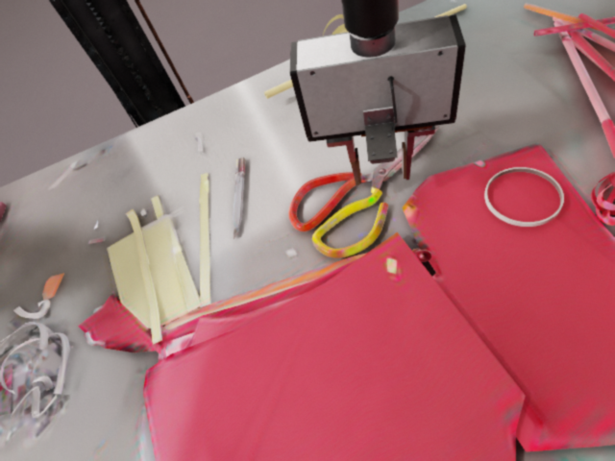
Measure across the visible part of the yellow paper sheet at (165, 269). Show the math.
Real size ≈ 3.3 cm
Edges: (151, 272), (175, 267)
Size in pixels = √((175 - 151)² + (272 - 267)²) = 25 px
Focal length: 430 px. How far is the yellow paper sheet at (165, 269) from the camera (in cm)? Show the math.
Depth = focal length × real size / size in pixels = 430 × 3.3 / 25 = 56.8 cm
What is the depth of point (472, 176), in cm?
53.6
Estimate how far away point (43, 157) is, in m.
1.924
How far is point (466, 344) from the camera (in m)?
0.422
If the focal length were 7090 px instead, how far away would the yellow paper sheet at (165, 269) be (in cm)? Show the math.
Depth = focal length × real size / size in pixels = 7090 × 3.3 / 25 = 935.9 cm
